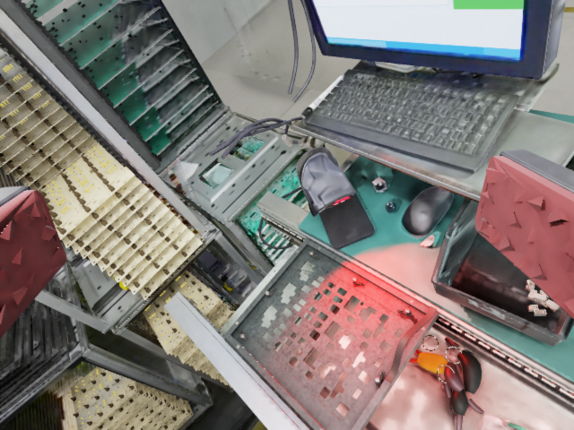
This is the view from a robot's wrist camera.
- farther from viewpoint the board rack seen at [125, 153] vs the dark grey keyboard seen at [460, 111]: board rack
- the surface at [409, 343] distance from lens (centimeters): 50.3
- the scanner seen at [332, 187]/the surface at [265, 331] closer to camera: scanner seen at [332, 187]
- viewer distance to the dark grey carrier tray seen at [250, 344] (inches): 23.7
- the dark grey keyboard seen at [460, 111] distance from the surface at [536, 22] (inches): 5.7
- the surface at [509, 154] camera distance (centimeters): 6.8
